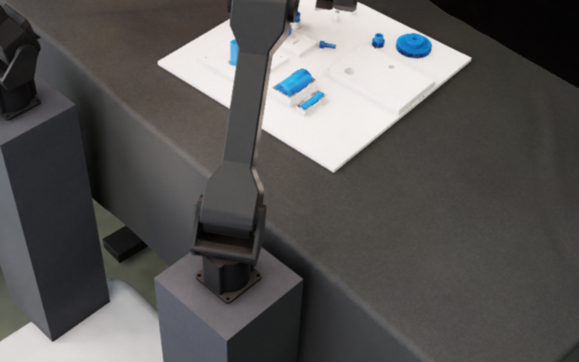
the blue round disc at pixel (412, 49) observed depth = 1.49 m
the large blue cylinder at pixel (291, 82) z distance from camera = 1.37 m
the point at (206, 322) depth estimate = 1.09 m
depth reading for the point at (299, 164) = 1.30 m
